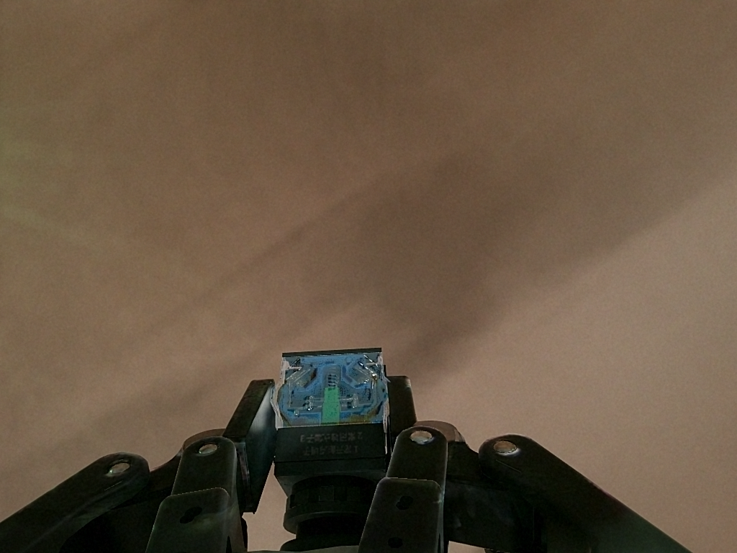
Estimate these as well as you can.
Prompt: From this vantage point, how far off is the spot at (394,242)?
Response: 259 millimetres.

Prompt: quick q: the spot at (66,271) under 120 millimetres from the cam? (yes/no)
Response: No.

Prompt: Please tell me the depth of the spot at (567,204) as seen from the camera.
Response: 259 millimetres.

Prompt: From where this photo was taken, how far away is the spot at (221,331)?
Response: 257 millimetres.

